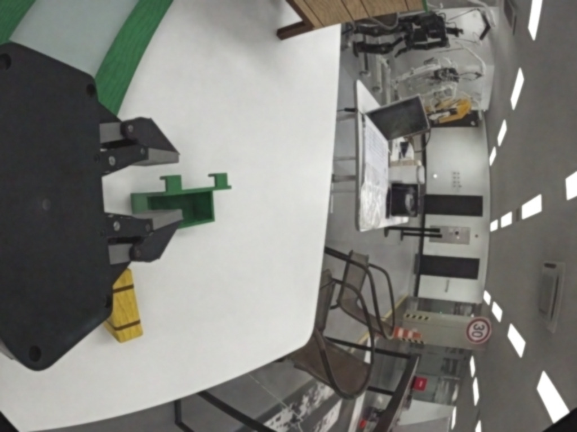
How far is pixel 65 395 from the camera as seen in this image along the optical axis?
128 mm

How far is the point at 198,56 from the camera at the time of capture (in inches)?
9.07

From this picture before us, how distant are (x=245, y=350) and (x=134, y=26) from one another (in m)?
0.369

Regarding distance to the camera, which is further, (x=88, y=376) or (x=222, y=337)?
(x=222, y=337)

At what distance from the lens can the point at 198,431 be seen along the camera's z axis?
1.141 meters

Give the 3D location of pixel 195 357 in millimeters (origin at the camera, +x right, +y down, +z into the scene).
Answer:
(-97, 148, 247)

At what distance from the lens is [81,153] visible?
63 mm

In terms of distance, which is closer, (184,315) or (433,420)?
(184,315)

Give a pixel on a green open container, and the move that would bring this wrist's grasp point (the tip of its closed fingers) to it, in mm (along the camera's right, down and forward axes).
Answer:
[201,207], offset (4, 11, 73)

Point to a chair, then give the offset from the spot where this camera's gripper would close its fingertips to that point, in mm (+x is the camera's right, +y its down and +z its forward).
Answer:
(337, 364), offset (332, 778, 1073)

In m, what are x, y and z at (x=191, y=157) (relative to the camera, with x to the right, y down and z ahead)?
(-0.091, -0.055, 0.239)

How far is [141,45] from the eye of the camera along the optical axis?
0.571 ft

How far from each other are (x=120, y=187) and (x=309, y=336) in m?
0.401

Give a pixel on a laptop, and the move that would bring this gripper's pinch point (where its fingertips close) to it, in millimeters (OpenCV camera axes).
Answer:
(378, 135), offset (475, -334, 956)

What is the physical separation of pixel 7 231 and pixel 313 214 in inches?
16.58

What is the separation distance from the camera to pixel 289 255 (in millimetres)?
391

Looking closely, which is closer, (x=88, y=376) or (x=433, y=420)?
(x=88, y=376)

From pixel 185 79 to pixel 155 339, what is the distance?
242mm

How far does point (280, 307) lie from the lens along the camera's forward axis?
0.376m

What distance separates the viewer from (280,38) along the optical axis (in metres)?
0.339
